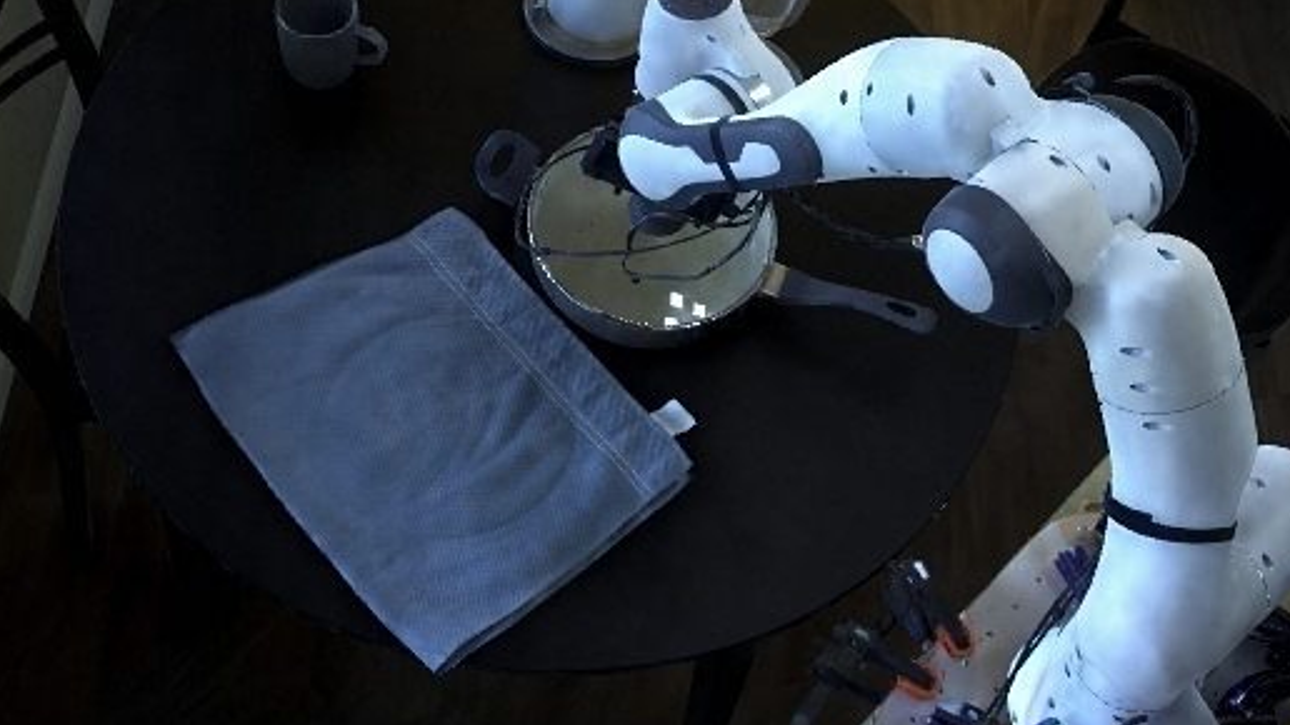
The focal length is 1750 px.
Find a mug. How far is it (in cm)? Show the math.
Pixel: (321, 48)
Edge pixels: (282, 51), (357, 11)
Size in the image = sqrt((357 - 282)^2 + (51 - 11)^2) = 85 px
Physical size ≈ 9.4 cm
Depth = focal length * physical size / size in the image = 1750 * 9.4 / 85 = 193.5 cm
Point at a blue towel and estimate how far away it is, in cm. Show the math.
Pixel: (418, 453)
Edge pixels: (295, 519), (551, 310)
Size in the image = sqrt((551 - 295)^2 + (519 - 310)^2) = 330 px
Physical size ≈ 34.2 cm
Depth = focal length * physical size / size in the image = 1750 * 34.2 / 330 = 181.4 cm
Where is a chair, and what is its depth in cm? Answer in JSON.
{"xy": [1261, 268], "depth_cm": 247.5}
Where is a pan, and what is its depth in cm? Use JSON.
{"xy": [776, 291], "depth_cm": 189.6}
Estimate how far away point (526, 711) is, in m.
2.390
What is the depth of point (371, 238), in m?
1.901
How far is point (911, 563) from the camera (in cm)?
170.5
